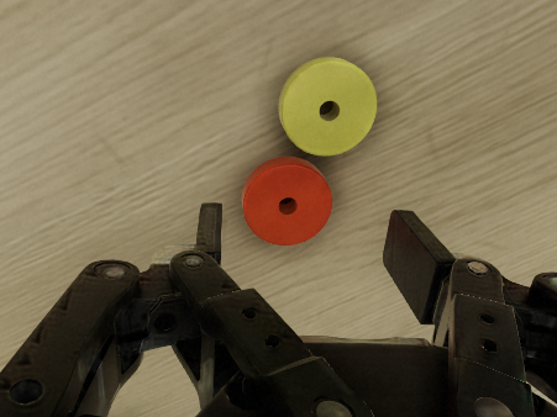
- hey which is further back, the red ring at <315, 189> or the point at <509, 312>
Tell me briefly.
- The red ring at <315, 189> is the farther one.
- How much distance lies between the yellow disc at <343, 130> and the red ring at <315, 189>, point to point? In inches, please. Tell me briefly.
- Around 1.0 in.
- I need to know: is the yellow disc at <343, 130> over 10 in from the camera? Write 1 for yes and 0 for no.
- 0
